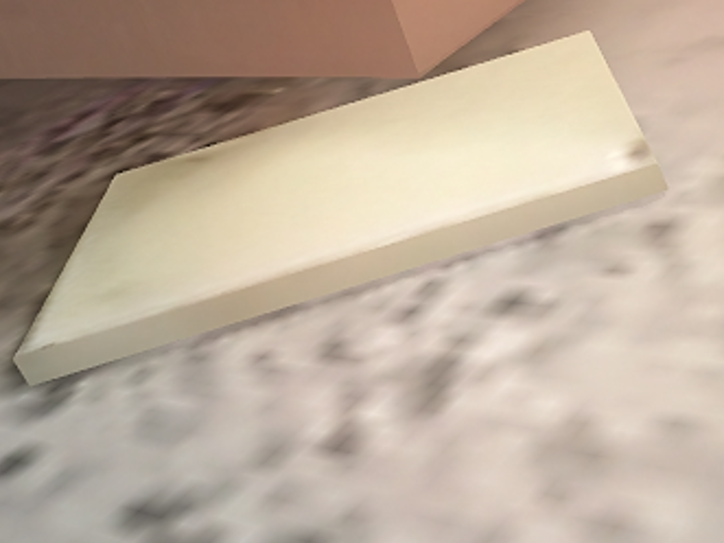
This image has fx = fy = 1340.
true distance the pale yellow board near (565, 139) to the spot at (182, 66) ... 6.5 inches.
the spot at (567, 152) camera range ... 9.4 inches.
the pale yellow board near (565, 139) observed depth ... 9.6 inches.
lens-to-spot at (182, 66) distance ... 15.0 inches.
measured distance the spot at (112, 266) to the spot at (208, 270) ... 1.0 inches.
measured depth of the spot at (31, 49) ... 17.0 inches.
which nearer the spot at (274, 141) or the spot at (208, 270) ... The spot at (208, 270).
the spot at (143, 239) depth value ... 10.6 inches.
